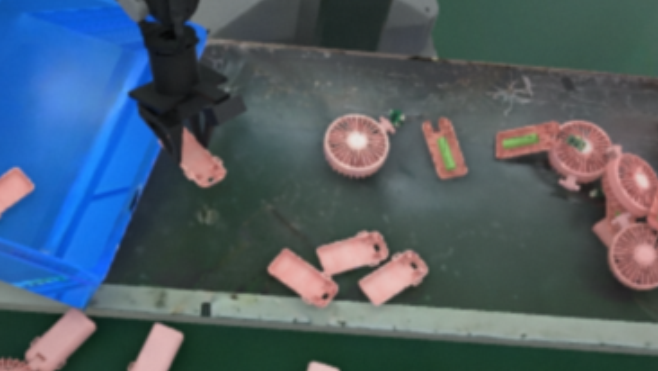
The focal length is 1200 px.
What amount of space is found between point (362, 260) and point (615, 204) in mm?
354

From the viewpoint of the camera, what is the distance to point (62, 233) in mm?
1583

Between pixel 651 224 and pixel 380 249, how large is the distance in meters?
0.365

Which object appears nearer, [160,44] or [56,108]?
[160,44]

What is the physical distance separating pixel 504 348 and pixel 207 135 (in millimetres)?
490

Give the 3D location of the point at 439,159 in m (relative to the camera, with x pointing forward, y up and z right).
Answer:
(1.709, 0.037, 0.157)

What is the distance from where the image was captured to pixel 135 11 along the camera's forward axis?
1340 mm

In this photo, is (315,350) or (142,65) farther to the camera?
(142,65)

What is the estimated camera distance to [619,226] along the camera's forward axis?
1638 mm

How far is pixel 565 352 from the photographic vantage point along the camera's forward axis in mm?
1608

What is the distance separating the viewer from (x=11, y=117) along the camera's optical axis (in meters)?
1.656

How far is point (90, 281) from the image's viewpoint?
1464 millimetres

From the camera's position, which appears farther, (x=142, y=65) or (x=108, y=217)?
(x=142, y=65)

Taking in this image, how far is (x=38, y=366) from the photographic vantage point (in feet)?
4.894

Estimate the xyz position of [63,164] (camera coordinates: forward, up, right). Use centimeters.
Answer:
(163.2, 2.8, -36.3)

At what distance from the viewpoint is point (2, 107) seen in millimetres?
1662

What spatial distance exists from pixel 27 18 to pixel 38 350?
0.513m
